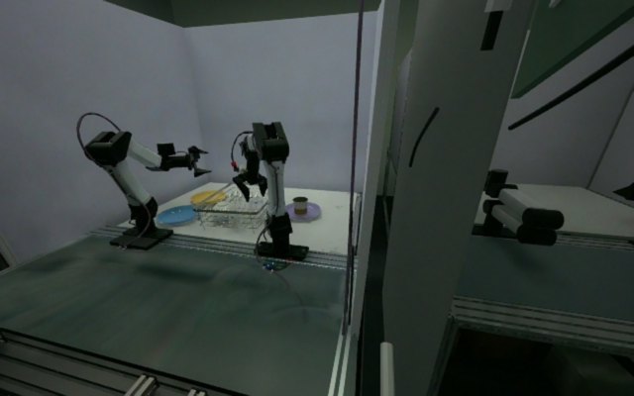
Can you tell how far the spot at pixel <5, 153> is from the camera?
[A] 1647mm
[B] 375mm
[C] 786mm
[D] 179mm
C
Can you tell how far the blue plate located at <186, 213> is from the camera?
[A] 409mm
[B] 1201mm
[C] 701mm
B
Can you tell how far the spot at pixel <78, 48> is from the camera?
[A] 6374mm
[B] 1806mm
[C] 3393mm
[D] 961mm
D
